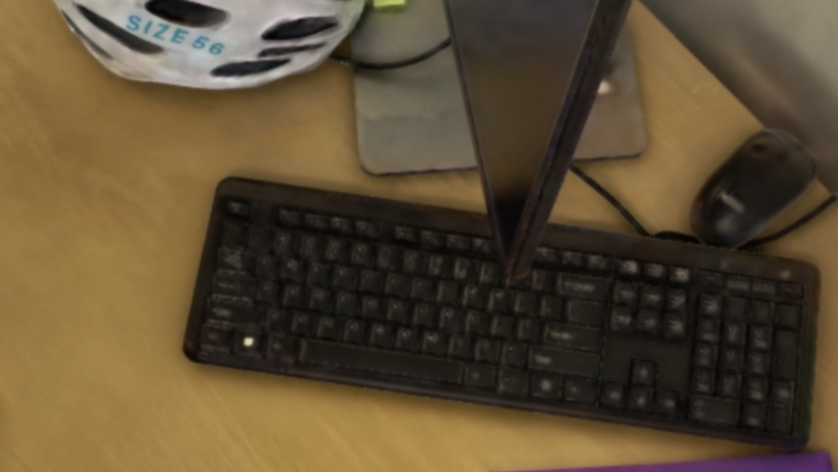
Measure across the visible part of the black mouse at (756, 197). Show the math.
Real size ≈ 5.9 cm
Edge pixels: (721, 162), (776, 218)
Size in the image = √((776 - 721)² + (218 - 162)²) = 78 px
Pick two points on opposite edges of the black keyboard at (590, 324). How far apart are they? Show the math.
Real size ≈ 45.0 cm
Edge pixels: (198, 267), (816, 358)
Size in the image = √((816 - 198)² + (358 - 267)²) = 625 px
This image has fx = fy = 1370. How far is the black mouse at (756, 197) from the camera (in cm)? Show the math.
Distance = focal length × real size / size in the image = 1370 × 5.9 / 78 = 103.6 cm
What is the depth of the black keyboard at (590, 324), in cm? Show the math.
Distance = focal length × real size / size in the image = 1370 × 45.0 / 625 = 98.6 cm
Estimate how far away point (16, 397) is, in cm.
96.6
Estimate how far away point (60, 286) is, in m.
1.00
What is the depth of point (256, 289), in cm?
98.6
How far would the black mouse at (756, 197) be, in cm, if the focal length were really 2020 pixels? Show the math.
Distance = focal length × real size / size in the image = 2020 × 5.9 / 78 = 152.8 cm
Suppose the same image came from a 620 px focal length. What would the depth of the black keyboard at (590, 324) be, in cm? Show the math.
Distance = focal length × real size / size in the image = 620 × 45.0 / 625 = 44.6 cm
